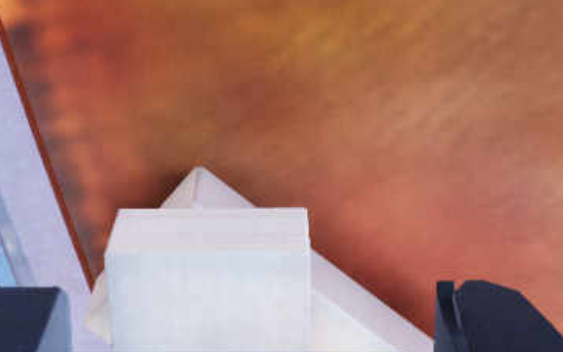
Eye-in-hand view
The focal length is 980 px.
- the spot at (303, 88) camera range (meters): 0.161
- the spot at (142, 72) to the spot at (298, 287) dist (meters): 0.045
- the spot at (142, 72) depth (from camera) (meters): 0.159
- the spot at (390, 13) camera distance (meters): 0.156
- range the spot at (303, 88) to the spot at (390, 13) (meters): 0.019
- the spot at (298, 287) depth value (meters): 0.141
